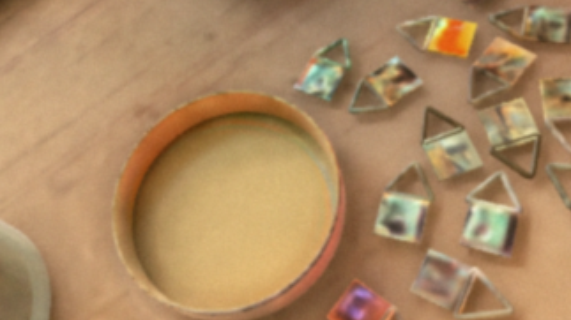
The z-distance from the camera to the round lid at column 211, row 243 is 18.5 cm.
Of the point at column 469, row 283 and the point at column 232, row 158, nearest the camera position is the point at column 469, row 283.
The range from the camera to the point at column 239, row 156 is 19.6 cm.
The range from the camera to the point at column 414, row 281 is 16.7 cm.
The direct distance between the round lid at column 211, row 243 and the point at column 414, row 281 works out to 6.5 cm.
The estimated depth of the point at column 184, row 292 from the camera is 17.9 cm.
